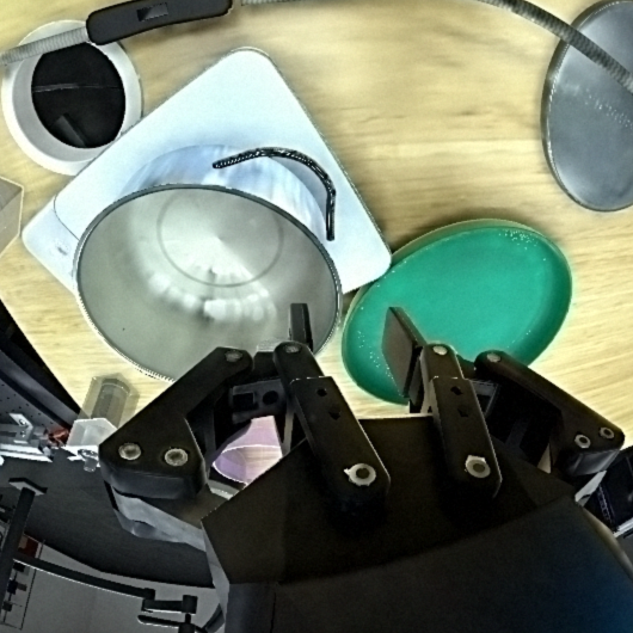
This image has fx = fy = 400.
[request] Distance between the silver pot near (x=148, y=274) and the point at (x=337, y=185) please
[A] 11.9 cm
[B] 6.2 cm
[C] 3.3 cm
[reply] [A] 11.9 cm
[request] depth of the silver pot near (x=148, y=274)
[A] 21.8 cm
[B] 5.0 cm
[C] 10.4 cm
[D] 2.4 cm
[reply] [A] 21.8 cm
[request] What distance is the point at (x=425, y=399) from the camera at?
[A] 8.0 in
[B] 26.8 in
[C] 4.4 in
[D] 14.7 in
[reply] [C] 4.4 in
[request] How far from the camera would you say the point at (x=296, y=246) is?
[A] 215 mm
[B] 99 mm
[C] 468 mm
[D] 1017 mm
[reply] [A] 215 mm
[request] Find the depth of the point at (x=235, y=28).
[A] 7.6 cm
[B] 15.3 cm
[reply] [B] 15.3 cm
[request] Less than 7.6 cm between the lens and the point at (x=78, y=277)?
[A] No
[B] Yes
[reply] [A] No
